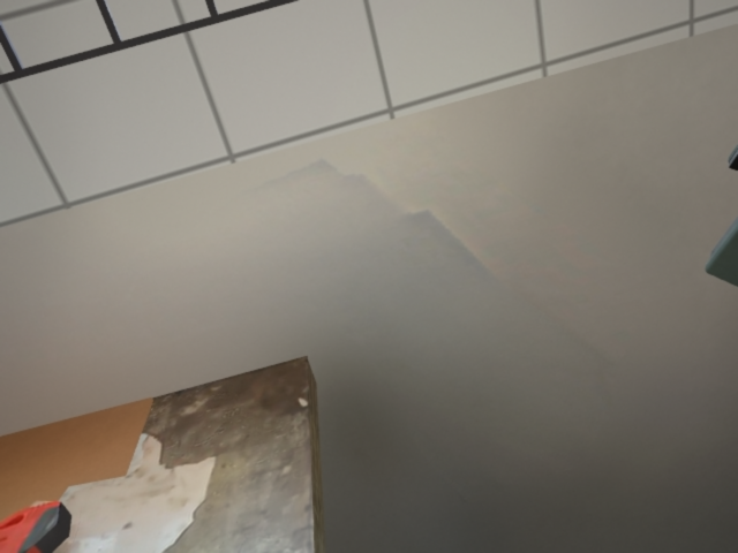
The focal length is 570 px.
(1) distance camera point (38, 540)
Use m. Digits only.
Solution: 0.352
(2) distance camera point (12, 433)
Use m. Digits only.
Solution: 0.494
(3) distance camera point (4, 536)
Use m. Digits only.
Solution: 0.363
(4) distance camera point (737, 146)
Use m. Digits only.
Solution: 0.248
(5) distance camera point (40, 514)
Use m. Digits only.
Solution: 0.371
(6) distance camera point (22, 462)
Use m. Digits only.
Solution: 0.453
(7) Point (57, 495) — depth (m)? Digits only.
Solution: 0.408
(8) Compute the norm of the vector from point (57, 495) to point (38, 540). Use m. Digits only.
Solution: 0.059
